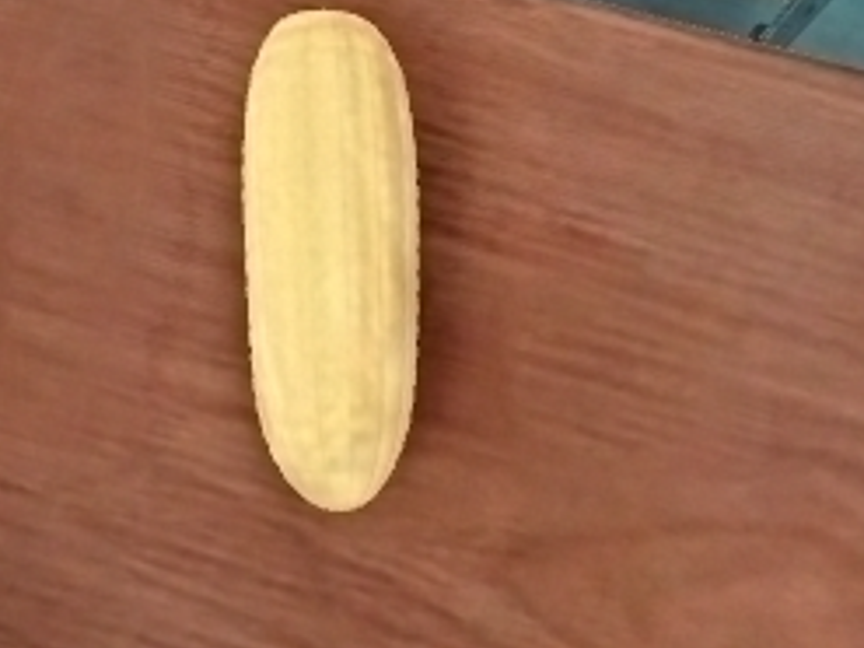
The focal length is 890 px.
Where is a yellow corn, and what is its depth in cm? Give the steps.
Location: (341, 288)
Endpoints: (330, 11), (330, 510)
Apparent size = 510 - 11 = 499 px
True size ≈ 9.0 cm
Distance = focal length × true size / apparent size = 890 × 9.0 / 499 = 16.1 cm
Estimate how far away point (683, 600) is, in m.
0.182
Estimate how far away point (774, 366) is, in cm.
18.3
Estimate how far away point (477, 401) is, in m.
0.185
